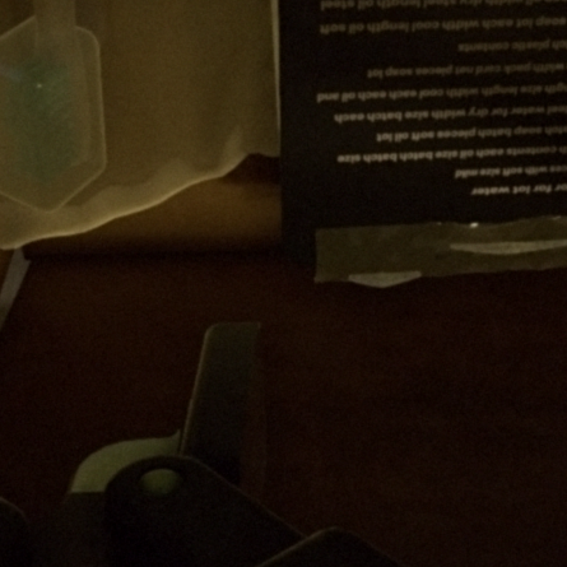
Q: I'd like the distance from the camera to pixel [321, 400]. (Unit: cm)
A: Its depth is about 19.4 centimeters.
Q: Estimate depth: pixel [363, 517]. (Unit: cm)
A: About 17.7 centimeters.
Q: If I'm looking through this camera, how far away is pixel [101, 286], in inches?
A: 8.4 inches, roughly.
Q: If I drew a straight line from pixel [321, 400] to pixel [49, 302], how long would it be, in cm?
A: About 5.5 centimeters, straight-line.
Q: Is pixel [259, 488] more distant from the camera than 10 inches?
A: No
